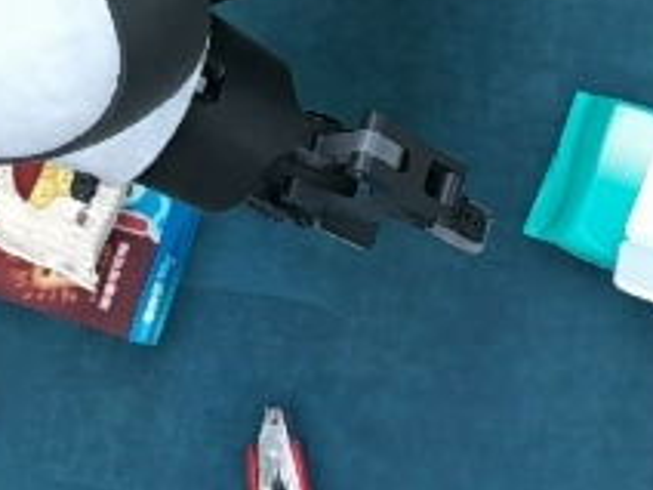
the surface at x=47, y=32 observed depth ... 19.0 centimeters
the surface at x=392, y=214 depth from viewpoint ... 40.8 centimeters
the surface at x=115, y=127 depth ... 22.2 centimeters
